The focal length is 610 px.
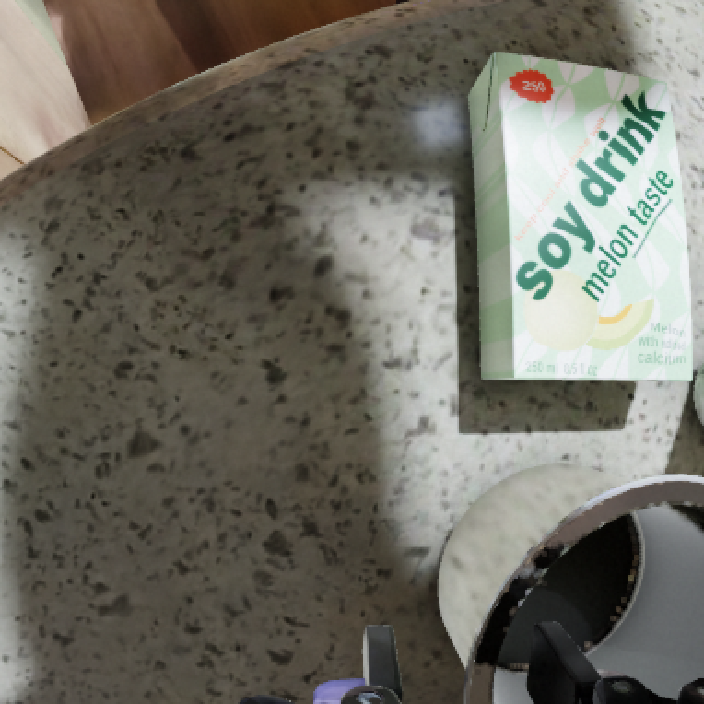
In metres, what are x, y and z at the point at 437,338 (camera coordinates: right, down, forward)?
(0.030, -0.005, 0.215)

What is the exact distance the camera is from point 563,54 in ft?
0.738

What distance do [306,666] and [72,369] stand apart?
14.0cm

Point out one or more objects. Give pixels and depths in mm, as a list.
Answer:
- green juice box [612,295]: 181 mm

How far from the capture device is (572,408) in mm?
217

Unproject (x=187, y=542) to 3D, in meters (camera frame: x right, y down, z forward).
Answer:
(-0.059, 0.067, 0.205)

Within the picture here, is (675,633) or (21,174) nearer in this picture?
(675,633)

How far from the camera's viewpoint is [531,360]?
0.585 feet

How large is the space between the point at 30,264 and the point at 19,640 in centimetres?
14.7

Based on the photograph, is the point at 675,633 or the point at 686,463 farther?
the point at 686,463

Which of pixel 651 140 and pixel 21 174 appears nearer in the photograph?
pixel 651 140

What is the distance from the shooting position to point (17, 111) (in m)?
0.539

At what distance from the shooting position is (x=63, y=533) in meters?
0.202

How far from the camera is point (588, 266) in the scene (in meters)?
0.181

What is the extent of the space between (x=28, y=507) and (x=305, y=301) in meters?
0.128

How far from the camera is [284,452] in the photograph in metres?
0.209

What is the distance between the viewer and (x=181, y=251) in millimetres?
210

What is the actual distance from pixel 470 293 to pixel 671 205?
79 mm
